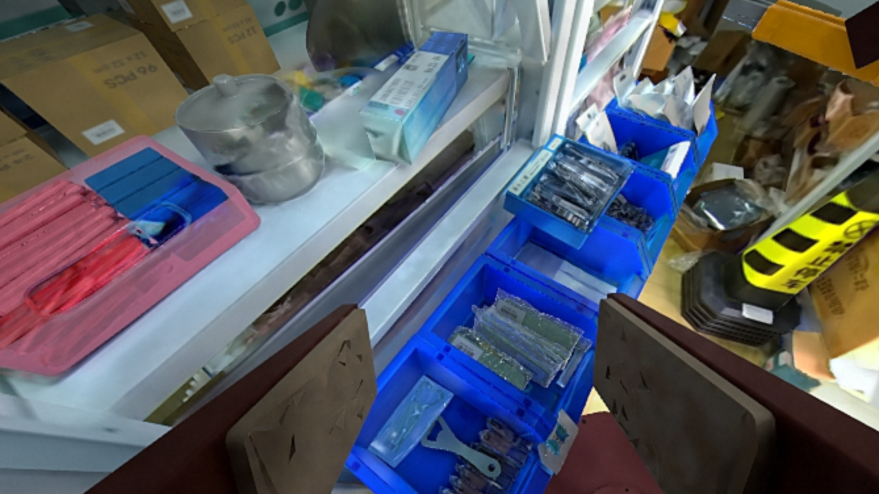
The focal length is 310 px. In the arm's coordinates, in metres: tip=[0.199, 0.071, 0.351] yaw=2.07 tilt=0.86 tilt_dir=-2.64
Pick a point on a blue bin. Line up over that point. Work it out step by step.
Blue bin: pixel (482, 288)
Going straight down, the gripper lands at: (481, 453)
Error right in the picture ~ 0.009 m
Error up in the picture ~ 0.184 m
Picture right, in the arm's axes = (cos(yaw), sin(yaw)) = (cos(2.07), sin(2.07)) = (-0.479, 0.878)
Picture up, in the arm's axes = (-sin(yaw), cos(yaw)) = (-0.878, -0.479)
Move = error right * picture right + error up * picture up = 0.009 * (-0.479, 0.878) + 0.184 * (-0.878, -0.479) = (-0.166, -0.080) m
New position = tip + move = (0.199, 0.071) + (-0.166, -0.080) = (0.033, -0.009) m
Length of the move = sqrt((-0.166)**2 + (-0.080)**2) = 0.184 m
Already lined up (within 0.02 m)? 0.184 >= 0.02, so no
